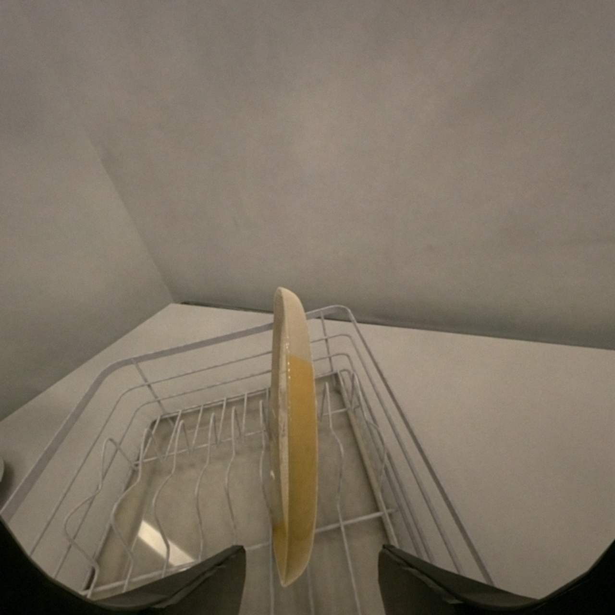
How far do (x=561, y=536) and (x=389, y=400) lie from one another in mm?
196

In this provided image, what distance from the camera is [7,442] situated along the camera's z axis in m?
0.48

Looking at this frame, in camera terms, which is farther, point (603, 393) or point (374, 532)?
point (603, 393)

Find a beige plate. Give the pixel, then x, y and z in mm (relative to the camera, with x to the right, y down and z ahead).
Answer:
(290, 330), at (-10, 14, 165)

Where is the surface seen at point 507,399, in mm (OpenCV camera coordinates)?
(258, 118, 359)

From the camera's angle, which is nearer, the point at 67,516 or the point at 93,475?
the point at 67,516

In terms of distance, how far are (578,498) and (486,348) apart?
0.21 metres

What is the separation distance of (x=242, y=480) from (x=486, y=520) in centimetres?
25.2

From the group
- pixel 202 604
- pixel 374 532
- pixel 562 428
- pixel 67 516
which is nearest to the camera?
pixel 202 604

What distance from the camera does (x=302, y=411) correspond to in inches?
5.58

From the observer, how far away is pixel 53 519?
0.35 metres

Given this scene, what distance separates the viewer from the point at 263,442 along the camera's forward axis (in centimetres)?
26.0

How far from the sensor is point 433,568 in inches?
2.82

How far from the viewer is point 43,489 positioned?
386 millimetres

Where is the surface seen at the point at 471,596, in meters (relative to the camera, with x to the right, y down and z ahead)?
(0.031, 0.055, 0.053)

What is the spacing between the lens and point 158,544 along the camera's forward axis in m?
0.29

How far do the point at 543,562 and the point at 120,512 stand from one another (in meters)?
0.40

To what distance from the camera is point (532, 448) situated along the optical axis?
0.30 m
